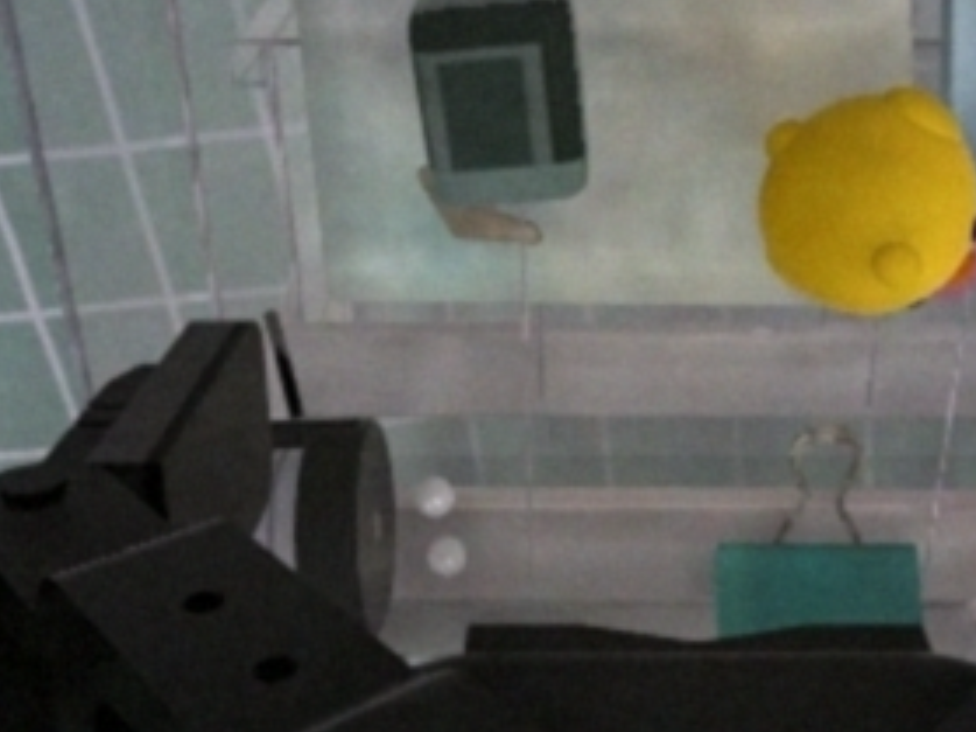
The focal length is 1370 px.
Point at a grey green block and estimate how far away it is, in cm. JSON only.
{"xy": [536, 120], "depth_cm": 19.9}
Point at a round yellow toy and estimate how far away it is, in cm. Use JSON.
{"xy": [911, 187], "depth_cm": 19.7}
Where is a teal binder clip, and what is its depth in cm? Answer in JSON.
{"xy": [879, 576], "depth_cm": 25.7}
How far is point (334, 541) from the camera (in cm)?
21.7
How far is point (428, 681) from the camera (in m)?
0.073
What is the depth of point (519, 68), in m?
0.195
